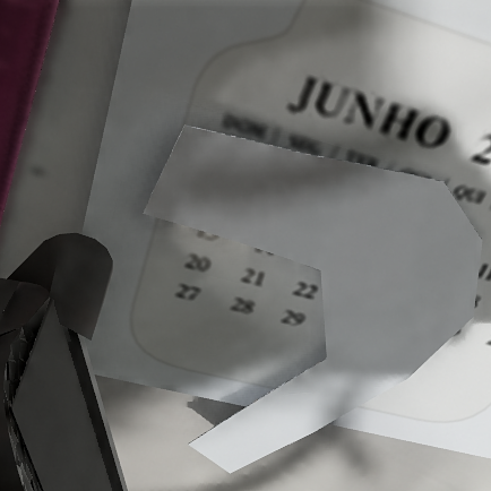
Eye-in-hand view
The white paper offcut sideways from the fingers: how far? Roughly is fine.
0.01 m right.
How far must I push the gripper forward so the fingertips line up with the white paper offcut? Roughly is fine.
About 0.01 m.
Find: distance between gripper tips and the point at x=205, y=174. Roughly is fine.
About 0.03 m.
